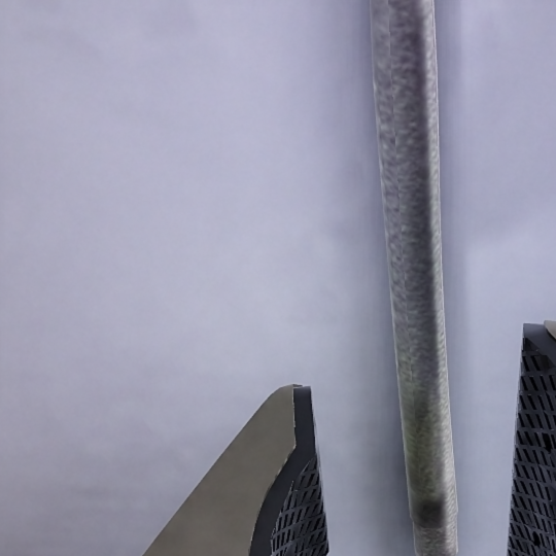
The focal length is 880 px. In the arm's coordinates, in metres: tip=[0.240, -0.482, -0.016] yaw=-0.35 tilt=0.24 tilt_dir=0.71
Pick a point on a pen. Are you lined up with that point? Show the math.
Pen: at (435, 546)
Going straight down, the gripper lands at: (395, 315)
Offset right in the image ≈ 0.005 m
Offset up in the image ≈ -0.052 m
Image right, in the arm's axes = (cos(yaw), sin(yaw)) = (cos(-0.35), sin(-0.35)) = (0.939, -0.343)
Image up, in the arm's axes = (-sin(yaw), cos(yaw)) = (0.343, 0.939)
Move = offset right × image right + offset up × image up = 0.005 × (0.939, -0.343) + (-0.052) × (0.343, 0.939) = (-0.013, -0.051) m
New position = tip + move = (0.240, -0.482) + (-0.013, -0.051) = (0.227, -0.533) m
Distance to move = √((-0.013)² + (-0.051)²) = 0.053 m
Lined up (within 0.02 m)? 0.053 ≥ 0.02, so no
